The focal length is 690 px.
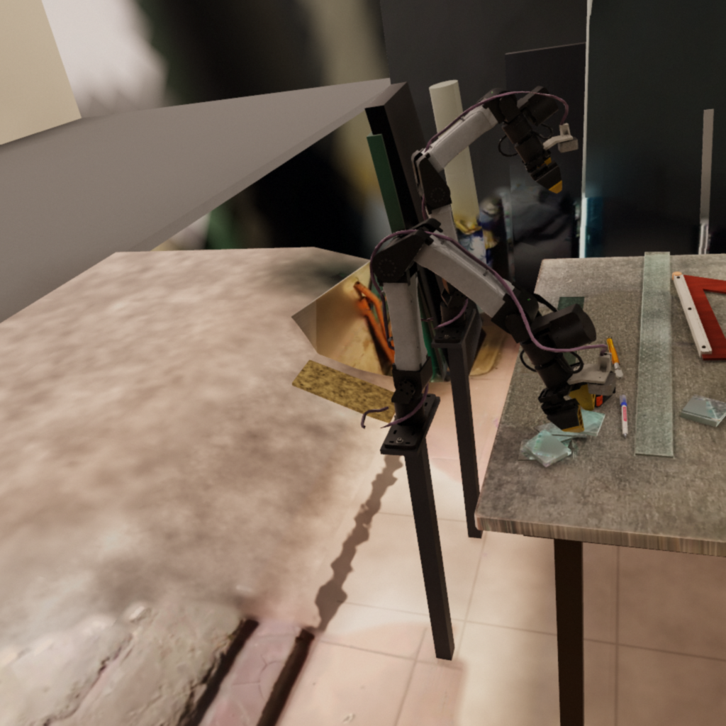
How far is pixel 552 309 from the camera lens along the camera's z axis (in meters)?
1.27

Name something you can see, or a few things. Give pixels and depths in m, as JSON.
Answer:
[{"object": "long patterned glass strip", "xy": [661, 439], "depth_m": 1.302}]

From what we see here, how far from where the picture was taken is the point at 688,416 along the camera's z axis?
1347 millimetres

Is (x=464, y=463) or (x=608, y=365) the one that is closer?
(x=608, y=365)

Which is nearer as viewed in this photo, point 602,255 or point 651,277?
point 651,277

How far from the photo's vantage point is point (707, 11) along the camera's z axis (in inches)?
94.27

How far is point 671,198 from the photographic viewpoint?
2.67 m

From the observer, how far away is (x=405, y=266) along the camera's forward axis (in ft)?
4.13

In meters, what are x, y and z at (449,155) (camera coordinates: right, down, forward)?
(0.206, -0.491, 1.628)

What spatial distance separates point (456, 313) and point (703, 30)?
153.4 cm

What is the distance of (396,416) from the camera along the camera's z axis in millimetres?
1476

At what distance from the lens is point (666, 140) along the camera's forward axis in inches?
102.39

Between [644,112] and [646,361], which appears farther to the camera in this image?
[644,112]

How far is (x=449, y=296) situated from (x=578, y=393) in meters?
0.59

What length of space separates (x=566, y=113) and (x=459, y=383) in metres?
0.74

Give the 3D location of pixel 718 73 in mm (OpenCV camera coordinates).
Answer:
(1270, -1034, 2457)

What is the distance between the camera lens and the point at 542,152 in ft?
5.40

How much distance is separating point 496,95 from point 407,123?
1.32 m
